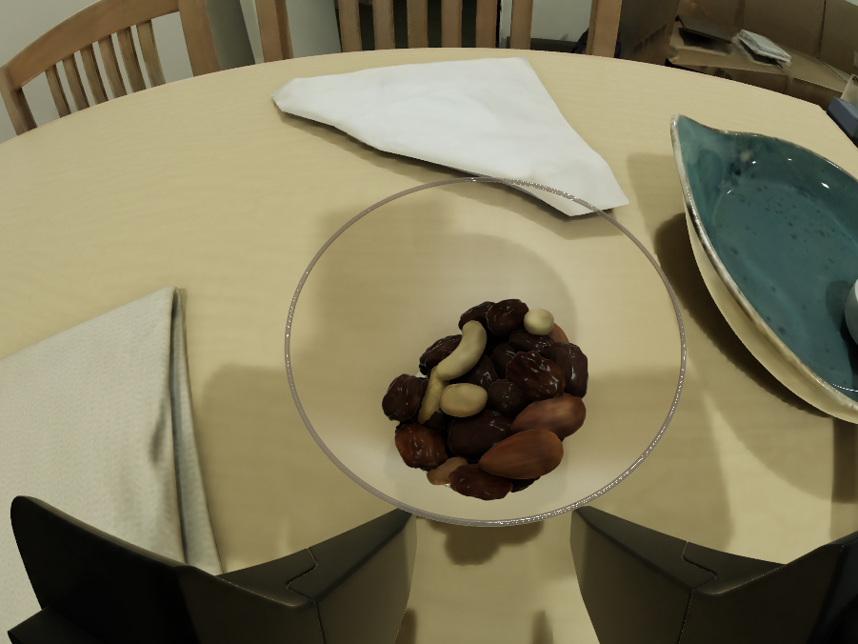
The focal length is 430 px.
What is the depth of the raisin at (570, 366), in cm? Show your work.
Real span ≈ 1.8 cm
Edges: (557, 342), (585, 395)
Span in the image = sqrt((585 - 557)^2 + (395 - 342)^2) = 60 px
Distance = focal length * real span / span in the image = 430 * 1.8 / 60 = 12.9 cm
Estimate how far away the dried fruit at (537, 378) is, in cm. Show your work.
Real span ≈ 1.7 cm
Edges: (514, 355), (555, 396)
Span in the image = sqrt((555 - 514)^2 + (396 - 355)^2) = 58 px
Distance = focal length * real span / span in the image = 430 * 1.7 / 58 = 12.6 cm
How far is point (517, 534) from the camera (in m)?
0.121
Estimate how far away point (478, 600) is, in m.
0.108
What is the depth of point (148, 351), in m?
0.139
